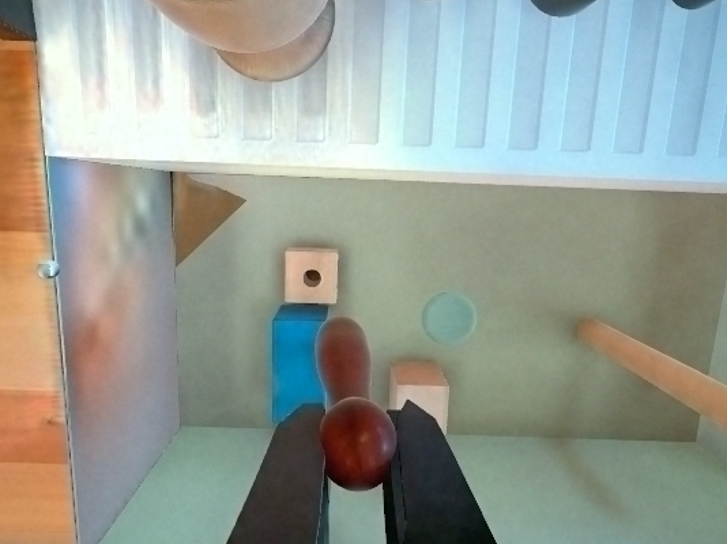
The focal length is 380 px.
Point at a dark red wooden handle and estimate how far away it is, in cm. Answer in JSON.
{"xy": [345, 431], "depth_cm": 7.6}
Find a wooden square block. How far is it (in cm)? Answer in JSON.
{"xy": [298, 293], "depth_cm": 21.5}
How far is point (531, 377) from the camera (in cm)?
23.9
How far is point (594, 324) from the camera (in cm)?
22.4
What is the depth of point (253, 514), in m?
0.065
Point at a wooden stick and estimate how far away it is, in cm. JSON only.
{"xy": [692, 384], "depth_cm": 15.7}
